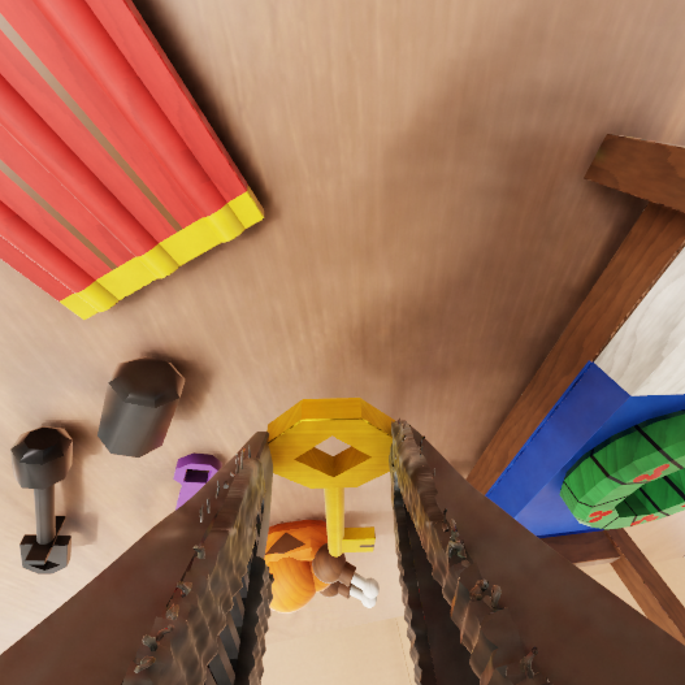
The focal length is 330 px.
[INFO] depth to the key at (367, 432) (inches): 3.4
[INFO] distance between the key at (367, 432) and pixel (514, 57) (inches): 4.0
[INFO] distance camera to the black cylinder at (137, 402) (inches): 4.1
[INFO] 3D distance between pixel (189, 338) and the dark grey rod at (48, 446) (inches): 2.8
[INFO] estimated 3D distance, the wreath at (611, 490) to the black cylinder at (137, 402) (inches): 6.4
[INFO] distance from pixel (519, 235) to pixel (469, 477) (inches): 5.4
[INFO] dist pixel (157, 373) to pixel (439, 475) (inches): 3.8
